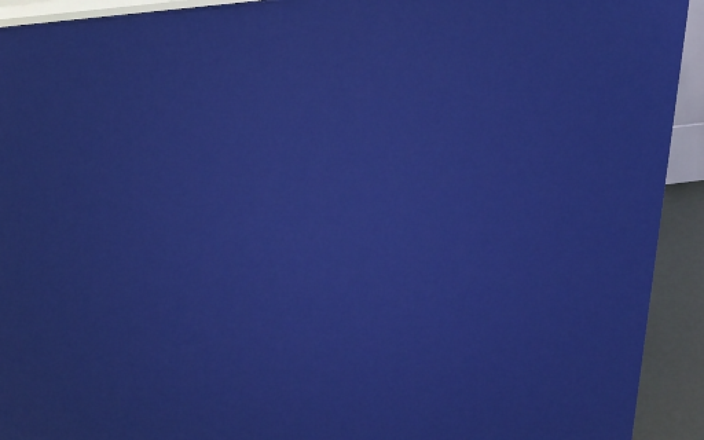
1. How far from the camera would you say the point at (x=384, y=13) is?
1.19m.
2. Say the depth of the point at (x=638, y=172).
1.29m.
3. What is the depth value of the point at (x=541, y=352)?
1.37m.
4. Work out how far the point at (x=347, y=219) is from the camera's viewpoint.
1.28m.
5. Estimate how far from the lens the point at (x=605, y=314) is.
1.36m.
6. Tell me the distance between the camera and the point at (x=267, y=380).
1.34m.
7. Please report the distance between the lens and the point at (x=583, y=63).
1.24m.
